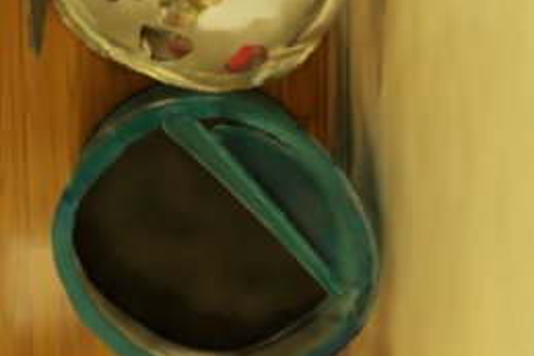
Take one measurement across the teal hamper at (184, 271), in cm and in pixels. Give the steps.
Real size ≈ 40.8 cm
Endpoints: (109, 347), (315, 142)
Apparent size = √((315 − 109)² + (347 − 142)²) = 291 px
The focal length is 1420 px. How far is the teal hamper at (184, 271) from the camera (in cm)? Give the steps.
Depth = focal length × real size / apparent size = 1420 × 40.8 / 291 = 199.1 cm
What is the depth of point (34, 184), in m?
2.459
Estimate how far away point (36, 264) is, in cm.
248.8
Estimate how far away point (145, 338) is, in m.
2.169
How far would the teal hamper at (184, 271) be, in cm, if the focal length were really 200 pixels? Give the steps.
Depth = focal length × real size / apparent size = 200 × 40.8 / 291 = 28.0 cm
